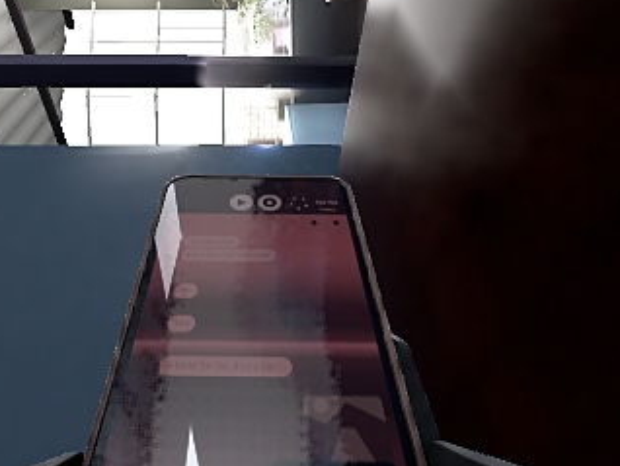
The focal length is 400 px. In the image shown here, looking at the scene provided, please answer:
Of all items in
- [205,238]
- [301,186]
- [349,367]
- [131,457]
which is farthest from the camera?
[301,186]

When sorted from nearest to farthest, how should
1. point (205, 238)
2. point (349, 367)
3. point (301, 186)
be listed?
point (349, 367) < point (205, 238) < point (301, 186)

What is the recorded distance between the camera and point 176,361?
104 millimetres

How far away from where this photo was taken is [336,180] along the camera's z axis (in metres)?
0.17

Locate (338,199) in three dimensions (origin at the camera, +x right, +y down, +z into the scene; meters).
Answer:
(0.008, -0.011, 0.157)

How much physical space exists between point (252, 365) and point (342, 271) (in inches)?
1.65

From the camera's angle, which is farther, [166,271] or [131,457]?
[166,271]

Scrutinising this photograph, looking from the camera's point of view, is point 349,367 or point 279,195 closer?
point 349,367

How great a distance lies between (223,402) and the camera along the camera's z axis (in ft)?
0.33

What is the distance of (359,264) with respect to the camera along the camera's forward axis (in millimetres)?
136

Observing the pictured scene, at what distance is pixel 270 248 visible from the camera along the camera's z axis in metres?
0.14

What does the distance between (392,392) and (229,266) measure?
0.06 meters

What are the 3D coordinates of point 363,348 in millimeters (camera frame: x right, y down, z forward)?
(12, 32, 115)

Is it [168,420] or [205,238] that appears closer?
[168,420]

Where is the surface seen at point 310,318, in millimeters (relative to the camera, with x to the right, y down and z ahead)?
(-2, 26, 119)

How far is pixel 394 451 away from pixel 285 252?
62 millimetres

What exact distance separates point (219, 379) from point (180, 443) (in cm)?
1.7

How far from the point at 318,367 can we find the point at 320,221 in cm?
5.5

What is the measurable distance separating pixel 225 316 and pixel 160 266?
1.14 inches

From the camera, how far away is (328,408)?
103 mm

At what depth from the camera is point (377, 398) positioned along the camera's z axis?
0.11 m

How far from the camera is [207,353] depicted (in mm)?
107

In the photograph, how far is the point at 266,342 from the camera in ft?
0.37
